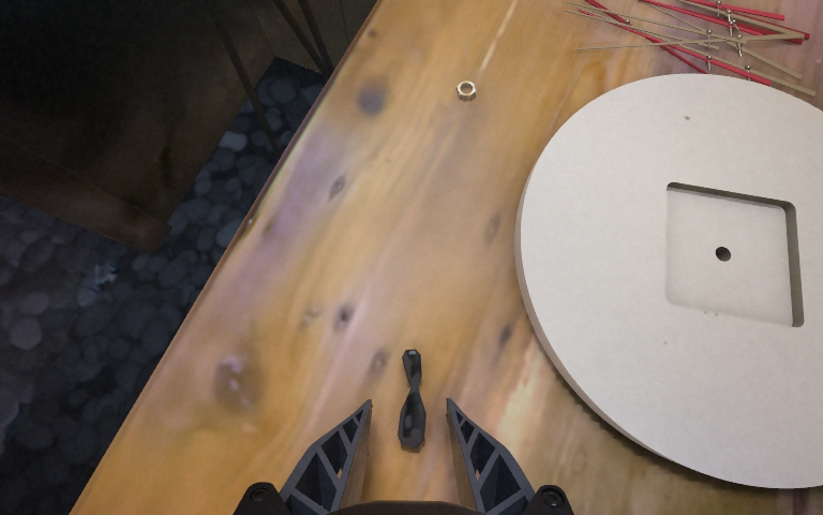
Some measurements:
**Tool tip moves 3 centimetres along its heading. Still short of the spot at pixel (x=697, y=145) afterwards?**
yes

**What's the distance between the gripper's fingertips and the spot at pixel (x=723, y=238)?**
The distance separating the spot at pixel (x=723, y=238) from the fingertips is 18.0 centimetres.

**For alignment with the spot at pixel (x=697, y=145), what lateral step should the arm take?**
Measured left/right from the fingertips, the spot at pixel (x=697, y=145) sits 15.2 centimetres right.

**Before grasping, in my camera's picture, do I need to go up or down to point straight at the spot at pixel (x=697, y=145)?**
Going by the hand-eye camera, the hand must shift toward the spot at pixel (x=697, y=145) up.

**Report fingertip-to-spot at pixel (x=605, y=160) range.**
The gap from the gripper tips to the spot at pixel (x=605, y=160) is around 16.1 centimetres.

